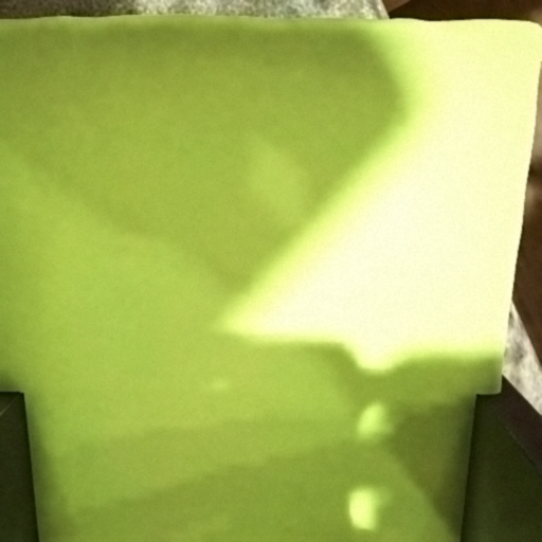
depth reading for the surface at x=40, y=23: 7.0 cm.
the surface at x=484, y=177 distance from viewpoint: 7.4 cm.
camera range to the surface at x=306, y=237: 7.6 cm.
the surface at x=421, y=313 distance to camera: 7.9 cm.
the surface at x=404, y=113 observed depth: 7.2 cm.
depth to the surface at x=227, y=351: 8.0 cm.
